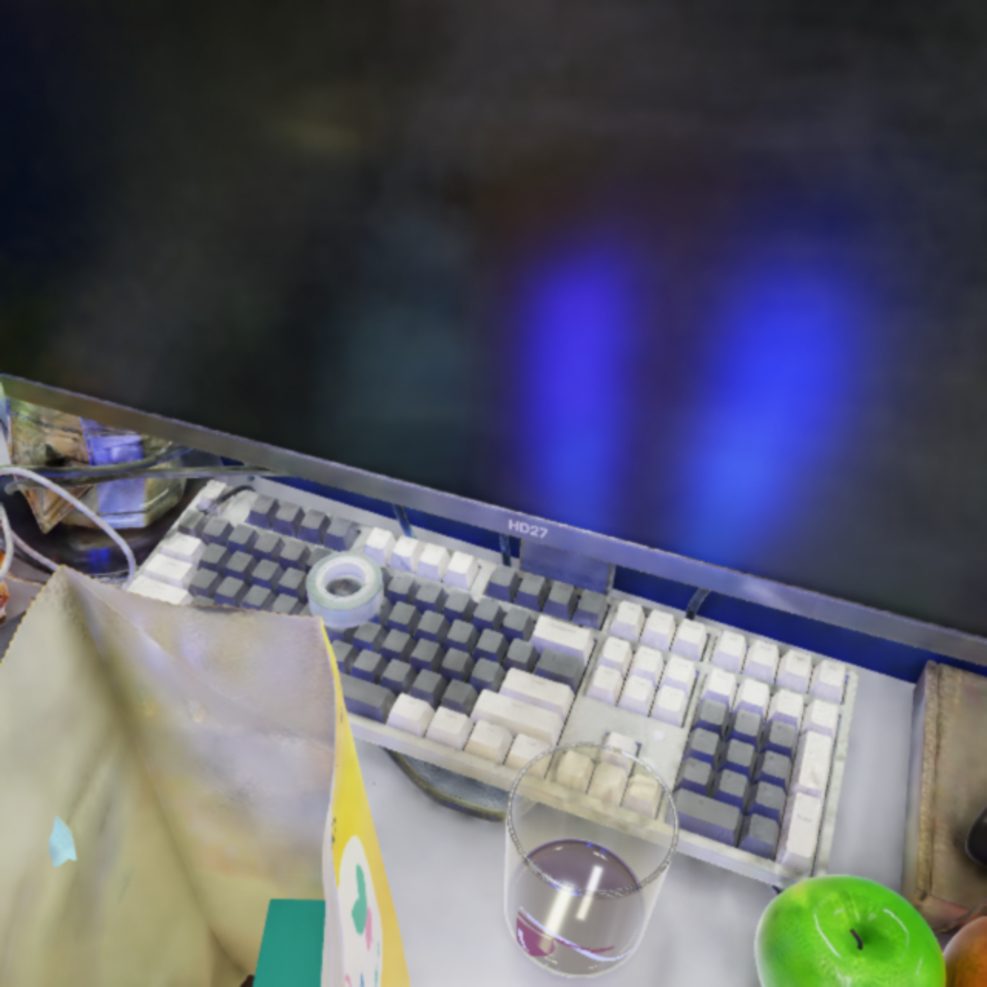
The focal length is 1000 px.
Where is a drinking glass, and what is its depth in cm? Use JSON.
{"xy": [608, 830], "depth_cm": 52.8}
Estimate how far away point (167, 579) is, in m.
0.628
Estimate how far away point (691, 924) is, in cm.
51.4
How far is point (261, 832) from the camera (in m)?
0.376
